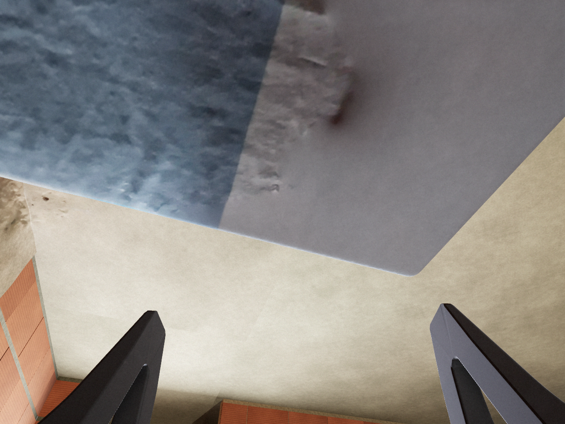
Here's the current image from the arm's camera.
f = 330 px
tool tip to pixel (233, 89) along axis: 133 mm
remaining TCP advance to pixel (464, 39): 133 mm
L/R of pixel (559, 13) w.r.t. gripper: right
pixel (233, 89) left or right of hand: left
